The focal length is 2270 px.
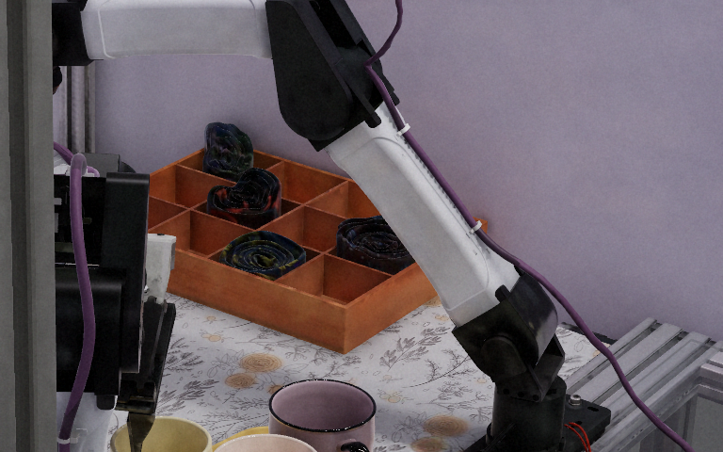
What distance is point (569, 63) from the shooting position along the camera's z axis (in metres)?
2.23

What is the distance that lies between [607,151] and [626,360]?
0.21 m

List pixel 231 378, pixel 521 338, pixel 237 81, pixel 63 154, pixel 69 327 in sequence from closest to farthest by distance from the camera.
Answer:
1. pixel 69 327
2. pixel 63 154
3. pixel 521 338
4. pixel 231 378
5. pixel 237 81

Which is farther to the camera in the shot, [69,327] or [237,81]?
[237,81]

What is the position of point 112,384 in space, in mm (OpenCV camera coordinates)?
(-150, 96, 1368)

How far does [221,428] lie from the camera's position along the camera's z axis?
203.4 centimetres

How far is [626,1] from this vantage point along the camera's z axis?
2.17m

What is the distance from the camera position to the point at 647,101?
219.3 cm

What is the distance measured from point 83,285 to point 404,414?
783 millimetres

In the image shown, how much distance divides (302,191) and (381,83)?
565 millimetres

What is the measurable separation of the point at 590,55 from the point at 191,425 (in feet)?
2.01

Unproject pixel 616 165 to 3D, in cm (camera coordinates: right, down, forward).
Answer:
(25.1, -6.0, 223.7)

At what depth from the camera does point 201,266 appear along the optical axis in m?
2.24

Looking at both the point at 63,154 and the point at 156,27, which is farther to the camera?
the point at 156,27

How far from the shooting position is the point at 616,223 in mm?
2260

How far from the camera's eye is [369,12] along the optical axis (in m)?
2.35

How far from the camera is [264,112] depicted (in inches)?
97.38

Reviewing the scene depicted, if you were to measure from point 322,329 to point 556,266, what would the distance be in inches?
11.15

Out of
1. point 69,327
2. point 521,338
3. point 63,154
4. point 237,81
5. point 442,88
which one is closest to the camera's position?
point 69,327

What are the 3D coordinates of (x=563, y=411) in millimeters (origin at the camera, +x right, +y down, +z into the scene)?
(176, 161, 1976)

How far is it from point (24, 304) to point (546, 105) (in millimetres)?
1400

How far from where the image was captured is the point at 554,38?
2229 mm

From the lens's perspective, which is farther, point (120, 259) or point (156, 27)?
point (156, 27)
